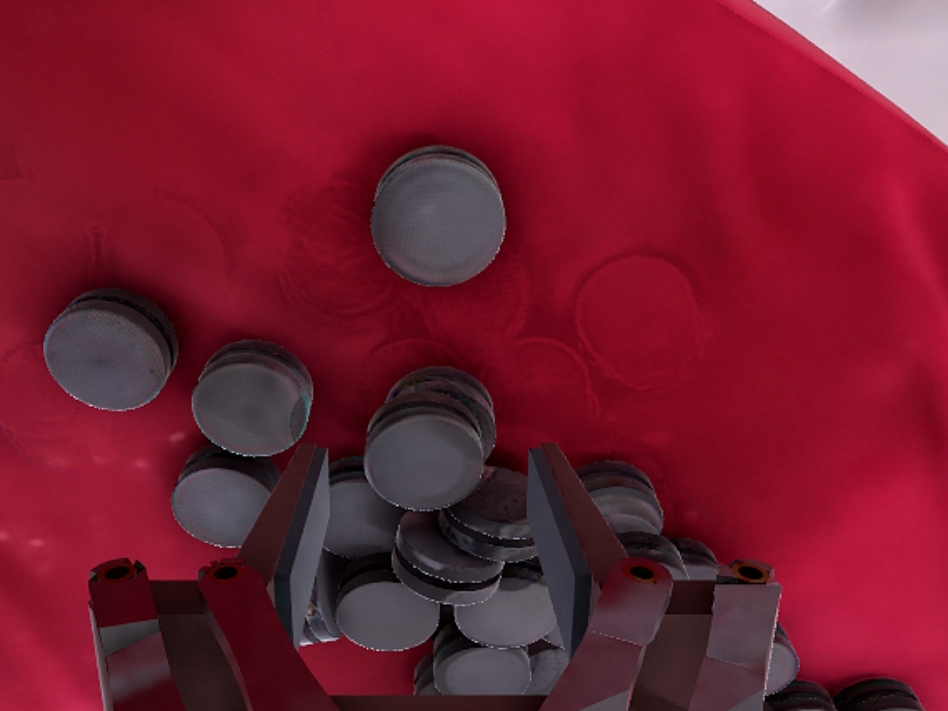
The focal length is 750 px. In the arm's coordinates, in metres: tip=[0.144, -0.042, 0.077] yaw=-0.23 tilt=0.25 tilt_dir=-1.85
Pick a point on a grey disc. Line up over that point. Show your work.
Grey disc: at (422, 468)
Spot straight below the gripper: (428, 458)
Gap right in the picture ≈ -0.001 m
Gap up in the picture ≈ -0.003 m
Picture right, in the arm's axes = (cos(yaw), sin(yaw)) = (cos(-0.23), sin(-0.23)) = (0.974, -0.228)
Picture up, in the arm's axes = (-sin(yaw), cos(yaw)) = (0.228, 0.974)
Move = gap right × picture right + gap up × picture up = -0.001 × (0.974, -0.228) + (-0.003) × (0.228, 0.974) = (-0.002, -0.003) m
Target = tip + move = (0.144, -0.042) + (-0.002, -0.003) = (0.142, -0.045) m
Distance to move = √((-0.002)² + (-0.003)²) = 0.004 m
Lined up already (within 0.02 m)? 0.004 < 0.02, so yes
